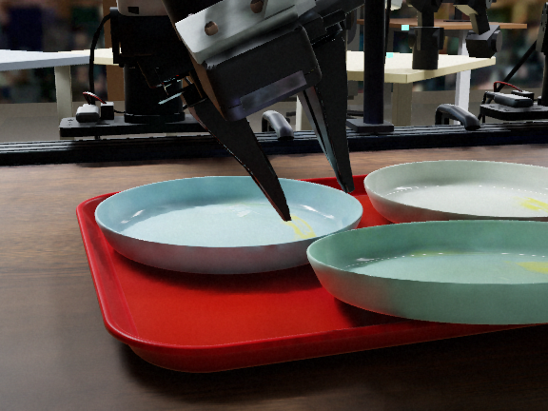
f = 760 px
Input: Distance from camera to the pale green plate at x=497, y=290: does it exceed 0.8 m?
Output: No
Input: Which is farther out, the spot at pixel x=455, y=164 or the spot at pixel x=130, y=98?
Output: The spot at pixel x=130, y=98
Input: From where the camera stands, is the spot at pixel x=82, y=322 or the spot at pixel x=126, y=269 closer?
Output: The spot at pixel x=82, y=322
Input: Estimate the distance between the camera and the spot at pixel x=201, y=282.
Output: About 0.455 m
